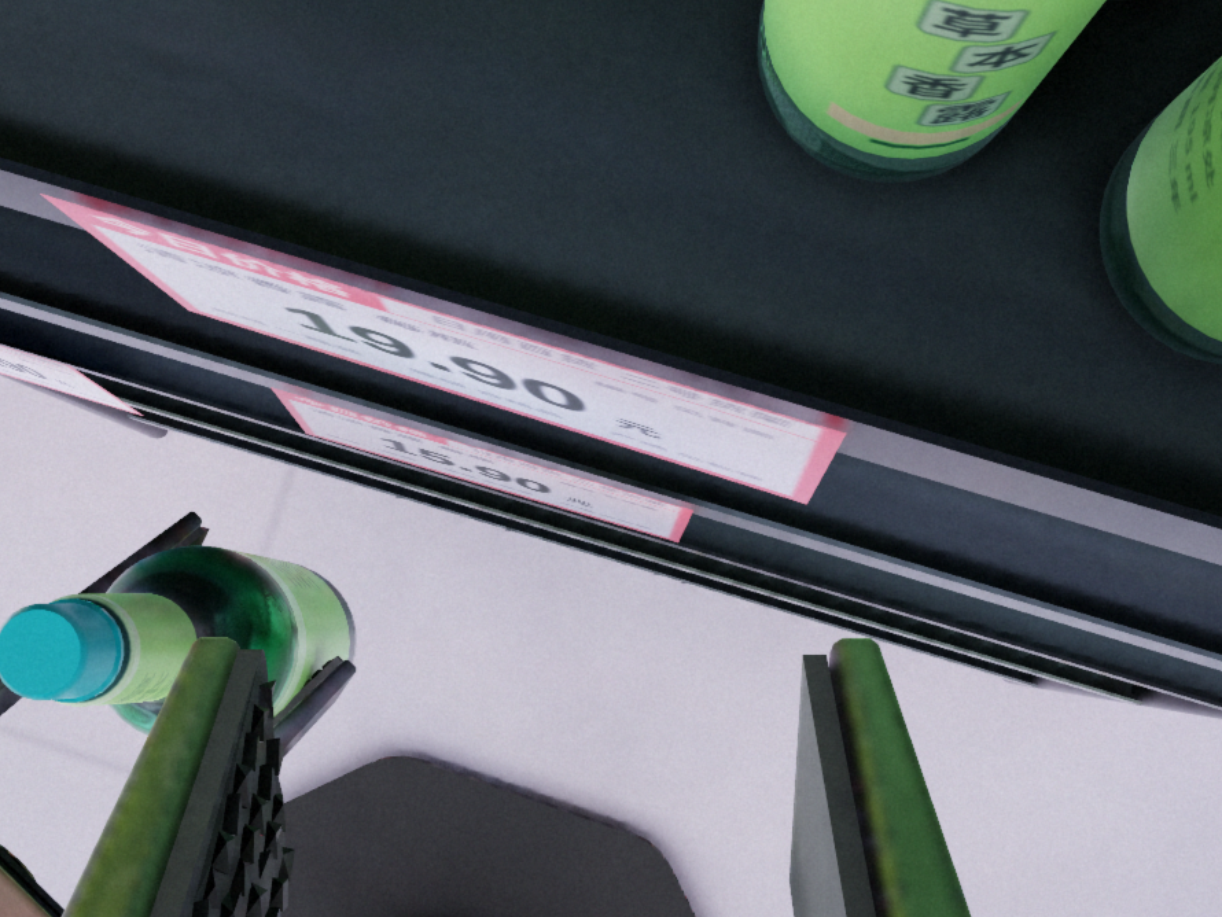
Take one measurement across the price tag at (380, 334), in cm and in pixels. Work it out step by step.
Real size ≈ 14.1 cm
Endpoints: (120, 257), (826, 468)
Size in pixels = √((826 - 120)² + (468 - 257)²) = 737 px
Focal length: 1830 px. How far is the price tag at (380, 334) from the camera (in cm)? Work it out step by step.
Depth = focal length · real size / size in pixels = 1830 · 14.1 / 737 = 35.0 cm
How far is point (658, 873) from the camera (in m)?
1.55
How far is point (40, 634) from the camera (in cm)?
31.9
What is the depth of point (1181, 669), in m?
0.90
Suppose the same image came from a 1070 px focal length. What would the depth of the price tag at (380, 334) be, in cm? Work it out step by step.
Depth = focal length · real size / size in pixels = 1070 · 14.1 / 737 = 20.5 cm
